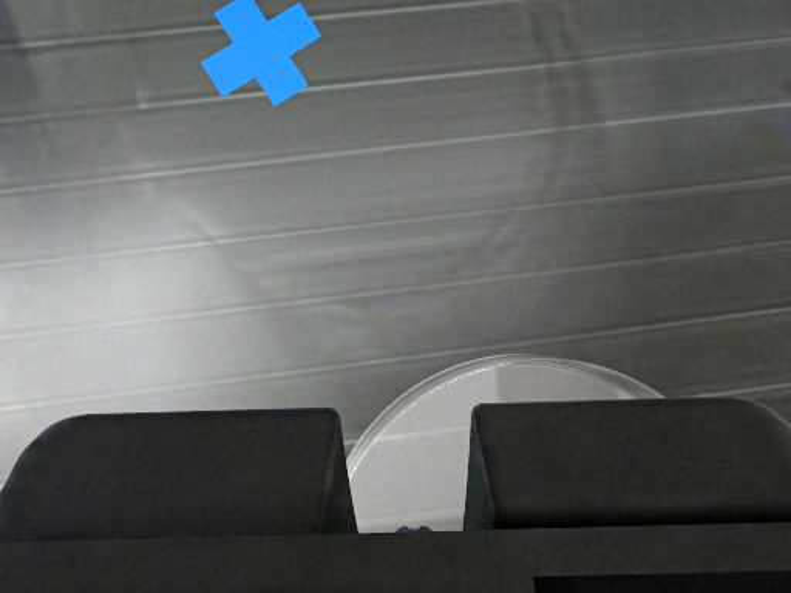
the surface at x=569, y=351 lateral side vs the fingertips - right
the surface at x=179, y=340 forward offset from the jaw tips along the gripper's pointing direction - 3.9 centimeters
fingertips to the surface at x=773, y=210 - 11.3 centimeters
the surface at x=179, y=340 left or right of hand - left
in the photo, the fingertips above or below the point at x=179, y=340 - below
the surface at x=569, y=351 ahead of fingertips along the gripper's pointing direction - 4.3 centimeters
